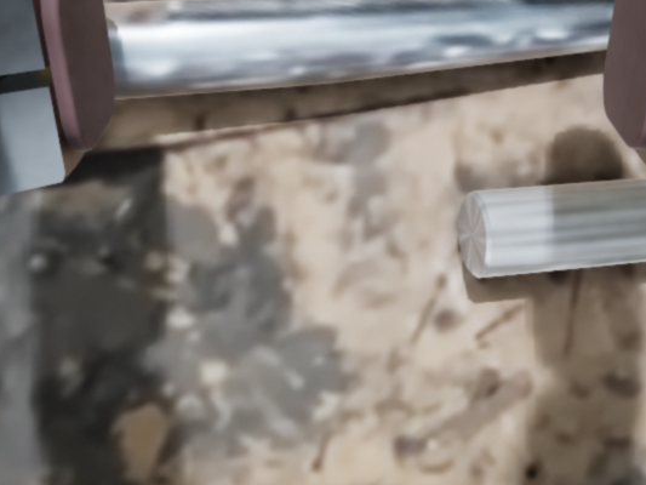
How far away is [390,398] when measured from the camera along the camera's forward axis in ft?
0.634

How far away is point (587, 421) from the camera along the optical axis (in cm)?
20.1

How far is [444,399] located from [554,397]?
0.101 ft

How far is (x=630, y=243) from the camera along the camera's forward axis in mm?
180

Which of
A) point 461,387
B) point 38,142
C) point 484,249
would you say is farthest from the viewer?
point 461,387

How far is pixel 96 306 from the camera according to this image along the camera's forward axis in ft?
0.600

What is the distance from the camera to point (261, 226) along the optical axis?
0.614ft

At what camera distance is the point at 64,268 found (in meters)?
0.182

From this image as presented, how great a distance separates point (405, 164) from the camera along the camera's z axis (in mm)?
191

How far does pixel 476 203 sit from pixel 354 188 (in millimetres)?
31

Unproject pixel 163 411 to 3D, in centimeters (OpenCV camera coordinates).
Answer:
(-3.9, 4.2, 18.6)

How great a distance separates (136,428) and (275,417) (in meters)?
0.034

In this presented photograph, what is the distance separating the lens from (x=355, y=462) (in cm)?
19.3

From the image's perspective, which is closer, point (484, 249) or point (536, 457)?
point (484, 249)

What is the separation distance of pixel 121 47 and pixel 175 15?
14 millimetres

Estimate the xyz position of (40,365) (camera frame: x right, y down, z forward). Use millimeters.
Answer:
(-68, 30, 182)

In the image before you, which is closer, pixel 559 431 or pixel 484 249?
pixel 484 249
